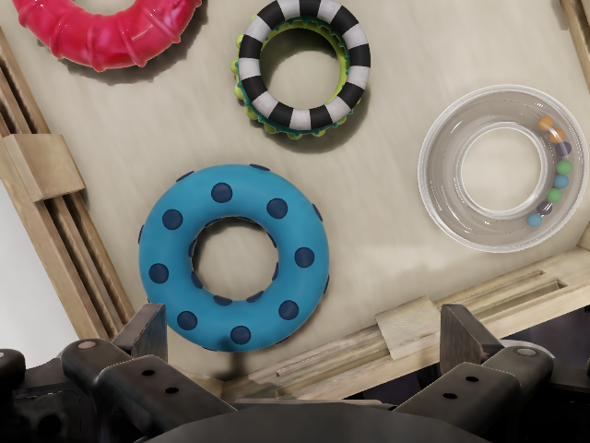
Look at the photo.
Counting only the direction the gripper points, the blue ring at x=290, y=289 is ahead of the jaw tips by 8.6 centimeters.
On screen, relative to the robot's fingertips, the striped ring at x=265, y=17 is higher.
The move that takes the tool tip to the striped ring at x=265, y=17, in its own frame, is 1.6 centimeters to the left, 11.7 centimeters up and 7.8 centimeters forward.
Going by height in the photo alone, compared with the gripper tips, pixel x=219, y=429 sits lower.
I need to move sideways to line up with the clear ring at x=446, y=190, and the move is 7.1 centimeters to the right.
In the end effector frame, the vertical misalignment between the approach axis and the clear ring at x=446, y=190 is 3.8 centimeters up.
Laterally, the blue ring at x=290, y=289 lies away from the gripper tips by 0.5 centimeters to the left.
